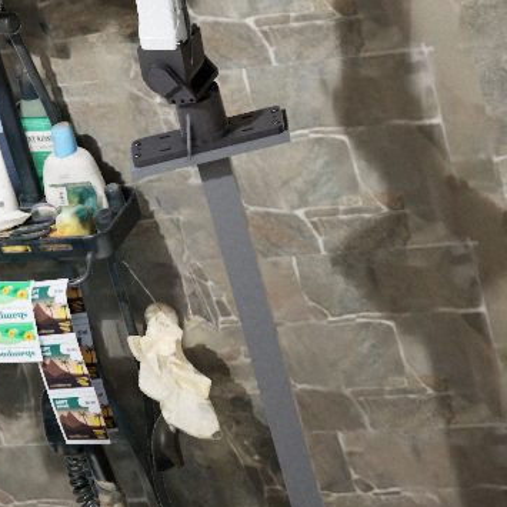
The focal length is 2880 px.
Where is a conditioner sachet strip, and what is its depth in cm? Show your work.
Location: (62, 313)
Edge pixels: (41, 371), (95, 356)
Apparent size = √((95 − 41)² + (371 − 356)²) = 56 px
True size ≈ 8.1 cm
Depth = focal length × true size ÷ apparent size = 2880 × 8.1 ÷ 56 = 416.6 cm
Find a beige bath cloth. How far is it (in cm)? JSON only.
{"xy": [159, 350], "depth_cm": 412.5}
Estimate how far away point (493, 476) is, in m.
4.199
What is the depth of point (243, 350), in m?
4.237
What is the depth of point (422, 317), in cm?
409.8
